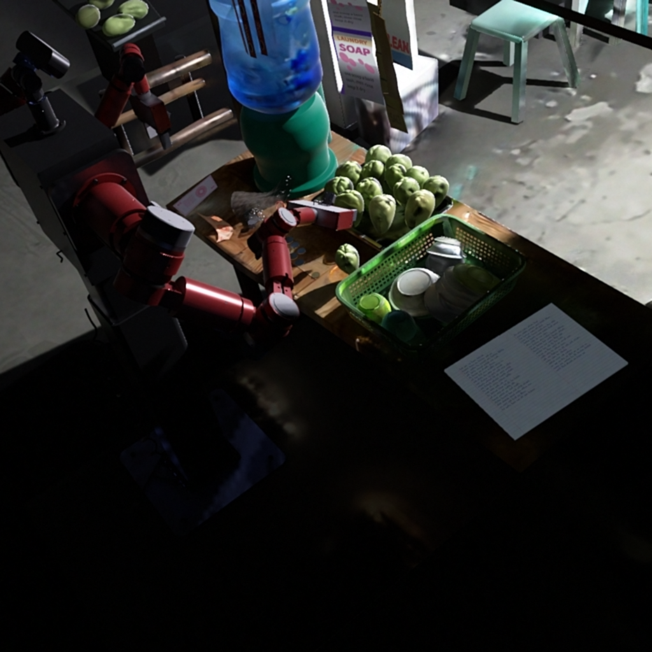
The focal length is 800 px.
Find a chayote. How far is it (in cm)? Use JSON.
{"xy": [421, 208], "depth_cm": 207.2}
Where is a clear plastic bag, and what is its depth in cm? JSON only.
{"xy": [262, 205], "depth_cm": 228.6}
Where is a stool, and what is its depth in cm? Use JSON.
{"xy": [512, 25], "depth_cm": 351.1}
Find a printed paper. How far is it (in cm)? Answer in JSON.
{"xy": [541, 353], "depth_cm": 180.7}
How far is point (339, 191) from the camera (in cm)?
215.7
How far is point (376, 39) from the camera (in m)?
1.652
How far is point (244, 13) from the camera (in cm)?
188.7
